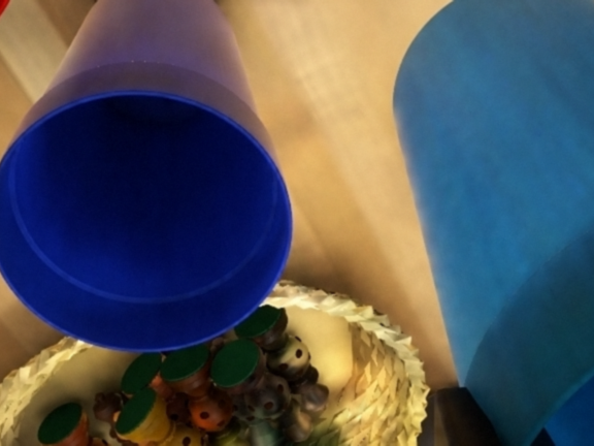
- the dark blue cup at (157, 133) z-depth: 41.0 cm
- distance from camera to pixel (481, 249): 17.1 cm
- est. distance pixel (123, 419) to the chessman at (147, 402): 1.7 cm
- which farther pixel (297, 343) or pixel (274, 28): Pixel (297, 343)
